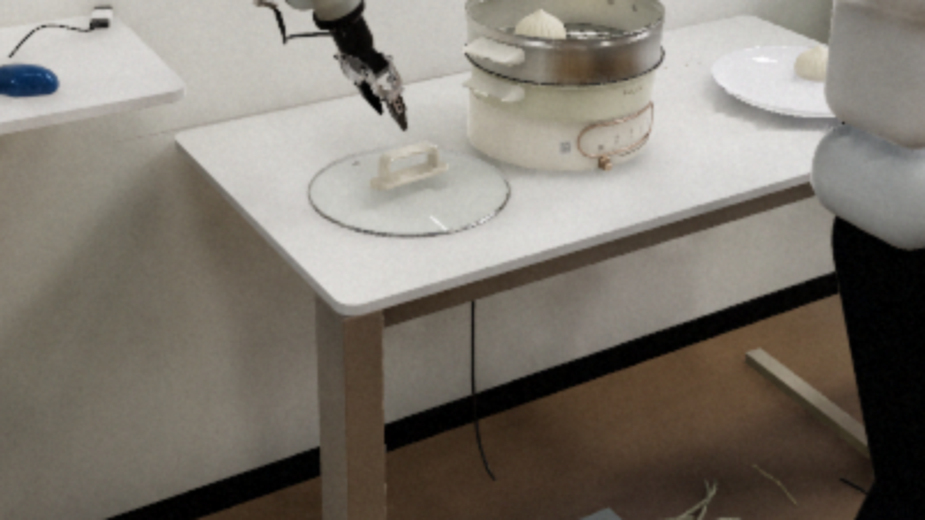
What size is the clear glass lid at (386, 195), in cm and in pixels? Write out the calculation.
Actual span ≈ 28.1 cm
Edge pixels: (313, 209), (503, 175)
Apparent span = √((503 - 313)² + (209 - 175)²) = 193 px
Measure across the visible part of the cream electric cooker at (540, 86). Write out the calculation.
Actual span ≈ 27.5 cm
Edge pixels: (469, 89), (655, 82)
Apparent span = √((655 - 469)² + (89 - 82)²) = 186 px
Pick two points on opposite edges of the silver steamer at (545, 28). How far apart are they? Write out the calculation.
Actual span ≈ 28.2 cm
Edge pixels: (467, 21), (662, 39)
Apparent span = √((662 - 467)² + (39 - 21)²) = 196 px
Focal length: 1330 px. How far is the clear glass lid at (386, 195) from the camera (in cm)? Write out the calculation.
Depth = focal length × actual span / apparent span = 1330 × 28.1 / 193 = 193.6 cm
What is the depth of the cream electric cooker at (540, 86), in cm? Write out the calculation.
Depth = focal length × actual span / apparent span = 1330 × 27.5 / 186 = 196.6 cm
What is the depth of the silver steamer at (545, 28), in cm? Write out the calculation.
Depth = focal length × actual span / apparent span = 1330 × 28.2 / 196 = 191.4 cm
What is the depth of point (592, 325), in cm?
268.8
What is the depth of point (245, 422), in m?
2.31
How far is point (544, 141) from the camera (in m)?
1.90
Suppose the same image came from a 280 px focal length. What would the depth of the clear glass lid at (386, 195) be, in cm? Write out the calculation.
Depth = focal length × actual span / apparent span = 280 × 28.1 / 193 = 40.8 cm
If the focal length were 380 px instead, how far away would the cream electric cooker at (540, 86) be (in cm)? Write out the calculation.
Depth = focal length × actual span / apparent span = 380 × 27.5 / 186 = 56.2 cm
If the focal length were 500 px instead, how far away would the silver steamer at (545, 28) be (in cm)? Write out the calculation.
Depth = focal length × actual span / apparent span = 500 × 28.2 / 196 = 71.9 cm
